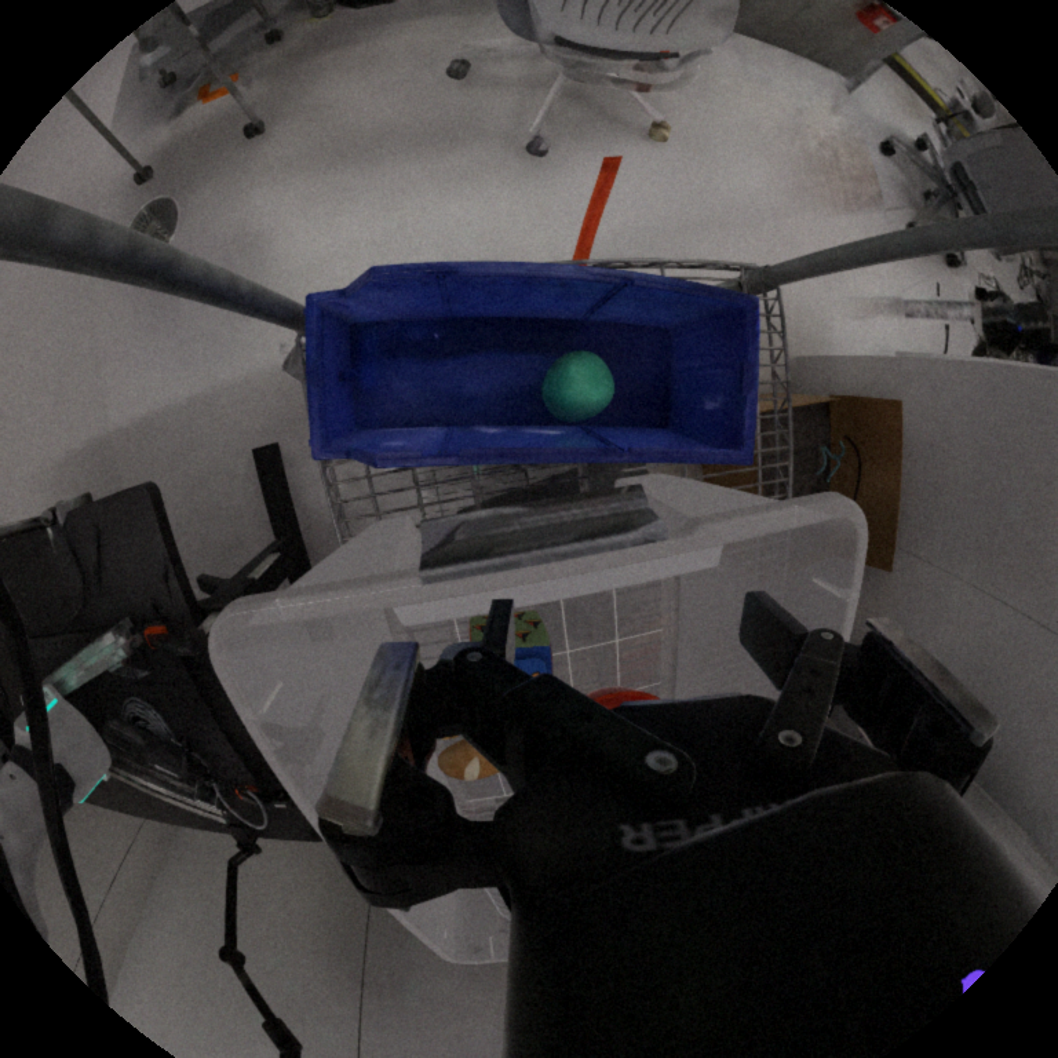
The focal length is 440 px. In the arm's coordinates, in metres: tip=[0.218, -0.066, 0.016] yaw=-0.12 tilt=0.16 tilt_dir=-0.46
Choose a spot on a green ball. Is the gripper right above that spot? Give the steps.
Green ball: pixel (576, 394)
Where the gripper would land: (602, 569)
Gap right in the picture: about 0.032 m (measured in the arm's xy plane; from this camera angle, the point appears left of the landing spot)
Gap up in the picture: about 0.076 m
Picture right, in the arm's axes = (cos(yaw), sin(yaw)) = (cos(-0.12), sin(-0.12)) = (0.993, -0.120)
Picture up, in the arm's axes = (-sin(yaw), cos(yaw)) = (0.120, 0.993)
Move = gap right * picture right + gap up * picture up = 0.032 * (0.993, -0.120) + 0.076 * (0.120, 0.993) = (0.041, 0.072) m
Target = tip + move = (0.218, -0.066) + (0.041, 0.072) = (0.259, 0.006) m
Length of the move = sqrt(0.041^2 + 0.072^2) = 0.083 m
Lined up (within 0.02 m)? 0.083 >= 0.02, so no
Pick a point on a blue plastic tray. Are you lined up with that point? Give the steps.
Blue plastic tray: pixel (681, 400)
Where the gripper would land: (602, 569)
Gap right in the picture: about 0.147 m
Gap up in the picture: about 0.073 m
Picture right, in the arm's axes = (cos(yaw), sin(yaw)) = (cos(-0.12), sin(-0.12)) = (0.993, -0.120)
Picture up, in the arm's axes = (-sin(yaw), cos(yaw)) = (0.120, 0.993)
Move = gap right * picture right + gap up * picture up = 0.147 * (0.993, -0.120) + 0.073 * (0.120, 0.993) = (0.155, 0.055) m
Target = tip + move = (0.218, -0.066) + (0.155, 0.055) = (0.373, -0.011) m
Length of the move = sqrt(0.155^2 + 0.055^2) = 0.164 m
Lined up (within 0.02 m)? 0.164 >= 0.02, so no
